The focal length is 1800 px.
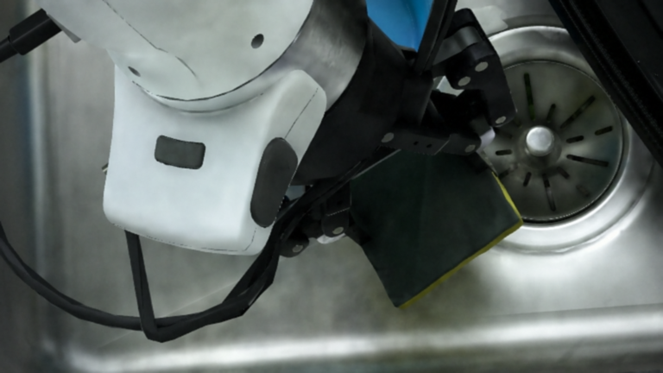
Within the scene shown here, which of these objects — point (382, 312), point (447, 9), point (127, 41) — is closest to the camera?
point (127, 41)

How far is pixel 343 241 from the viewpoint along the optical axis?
2.932ft

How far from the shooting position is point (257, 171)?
2.129 ft

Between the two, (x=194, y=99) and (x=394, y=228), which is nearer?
(x=194, y=99)

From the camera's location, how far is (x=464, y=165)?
0.832m

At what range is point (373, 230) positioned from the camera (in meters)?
0.840

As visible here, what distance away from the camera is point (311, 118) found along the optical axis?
665 mm

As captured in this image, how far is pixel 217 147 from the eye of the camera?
0.653 m

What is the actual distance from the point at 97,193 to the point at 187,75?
0.931ft

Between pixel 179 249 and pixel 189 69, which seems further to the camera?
pixel 179 249

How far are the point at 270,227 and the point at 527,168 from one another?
28.2cm

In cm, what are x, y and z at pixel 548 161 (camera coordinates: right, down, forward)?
(11.1, -1.3, 91.8)

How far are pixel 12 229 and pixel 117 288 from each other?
60 mm

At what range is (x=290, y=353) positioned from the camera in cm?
88.3

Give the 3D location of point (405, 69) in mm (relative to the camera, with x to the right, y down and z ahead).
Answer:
(30, -48, 738)

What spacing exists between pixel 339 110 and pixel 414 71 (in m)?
0.065

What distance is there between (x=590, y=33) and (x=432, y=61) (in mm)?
133

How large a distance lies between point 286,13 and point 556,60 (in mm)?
311

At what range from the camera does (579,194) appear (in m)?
0.902

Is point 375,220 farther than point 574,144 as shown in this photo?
No

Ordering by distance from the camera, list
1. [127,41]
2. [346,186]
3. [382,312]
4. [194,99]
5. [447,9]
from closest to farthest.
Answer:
[127,41] < [194,99] < [447,9] < [346,186] < [382,312]

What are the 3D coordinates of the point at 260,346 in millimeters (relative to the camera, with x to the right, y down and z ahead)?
(-35, 79, 886)

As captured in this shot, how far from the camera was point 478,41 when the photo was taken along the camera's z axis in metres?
0.753
